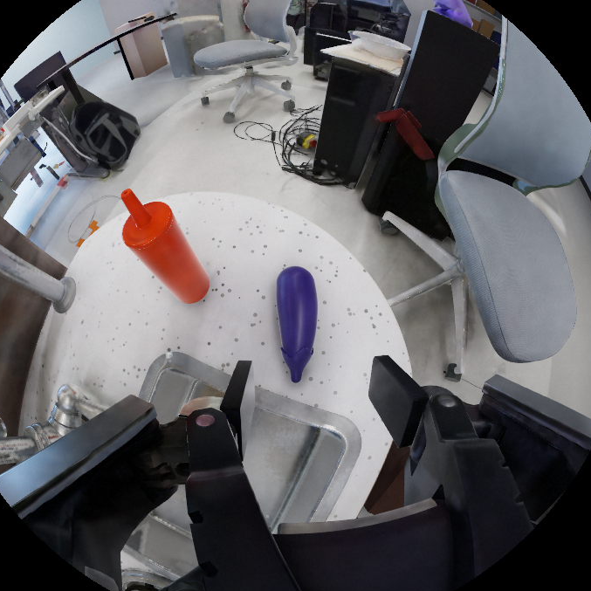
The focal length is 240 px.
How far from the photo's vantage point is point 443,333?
0.770 metres

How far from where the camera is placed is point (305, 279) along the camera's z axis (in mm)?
175

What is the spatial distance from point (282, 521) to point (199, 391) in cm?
17.3

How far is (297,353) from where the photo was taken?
0.533 feet

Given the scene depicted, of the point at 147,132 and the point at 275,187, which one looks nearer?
the point at 275,187

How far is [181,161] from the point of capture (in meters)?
0.987

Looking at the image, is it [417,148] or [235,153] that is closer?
[417,148]

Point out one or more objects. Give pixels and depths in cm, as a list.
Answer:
- purple eggplant (299, 302): 16.7 cm
- red squeeze bottle (185, 269): 15.0 cm
- white bowl (383, 48): 41.6 cm
- chair (501, 283): 33.3 cm

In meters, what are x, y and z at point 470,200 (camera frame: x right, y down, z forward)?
(0.389, -0.202, 0.402)

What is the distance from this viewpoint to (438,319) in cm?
78.6

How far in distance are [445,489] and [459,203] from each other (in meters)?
0.515

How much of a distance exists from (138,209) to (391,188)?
0.858 metres

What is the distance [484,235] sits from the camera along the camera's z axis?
0.368 metres

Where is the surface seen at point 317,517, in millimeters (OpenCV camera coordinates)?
(21, 181, 138)

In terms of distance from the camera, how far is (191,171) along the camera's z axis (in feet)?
3.152

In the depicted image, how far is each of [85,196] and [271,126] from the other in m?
1.150

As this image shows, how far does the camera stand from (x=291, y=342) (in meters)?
0.164

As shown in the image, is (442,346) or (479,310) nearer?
(479,310)
